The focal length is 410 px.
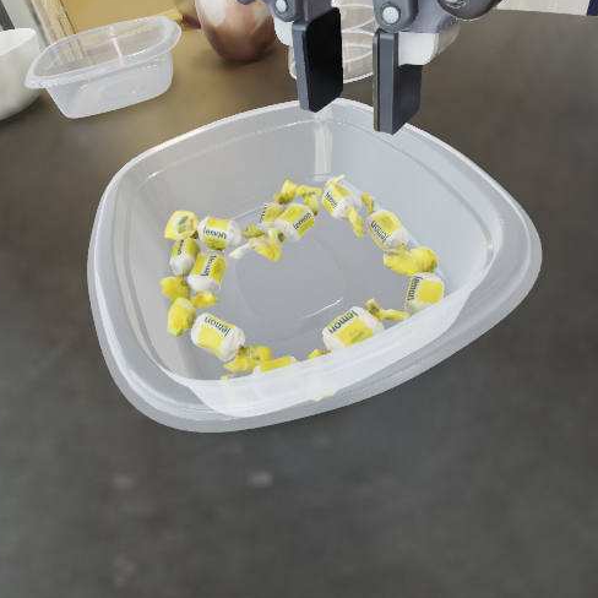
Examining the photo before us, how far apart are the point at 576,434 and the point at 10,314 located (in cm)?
26.7

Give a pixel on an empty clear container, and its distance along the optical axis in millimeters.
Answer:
(101, 71), 321 millimeters

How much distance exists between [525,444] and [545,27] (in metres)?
0.397

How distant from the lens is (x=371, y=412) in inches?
7.24

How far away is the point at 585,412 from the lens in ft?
0.588

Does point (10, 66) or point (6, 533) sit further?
point (10, 66)

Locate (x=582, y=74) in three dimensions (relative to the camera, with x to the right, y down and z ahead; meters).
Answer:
(0.214, -0.180, 0.311)

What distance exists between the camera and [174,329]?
0.652ft

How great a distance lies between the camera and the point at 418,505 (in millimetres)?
167

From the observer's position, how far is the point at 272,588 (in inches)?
6.21

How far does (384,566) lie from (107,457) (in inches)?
4.11

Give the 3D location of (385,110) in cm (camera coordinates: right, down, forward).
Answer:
(2.9, -6.7, 13.2)

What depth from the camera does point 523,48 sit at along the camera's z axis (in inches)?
13.72

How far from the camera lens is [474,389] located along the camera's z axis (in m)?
0.186

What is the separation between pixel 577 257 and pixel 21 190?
0.384m

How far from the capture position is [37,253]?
0.257 metres

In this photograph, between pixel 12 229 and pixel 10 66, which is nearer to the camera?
pixel 12 229

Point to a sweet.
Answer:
(294, 218)
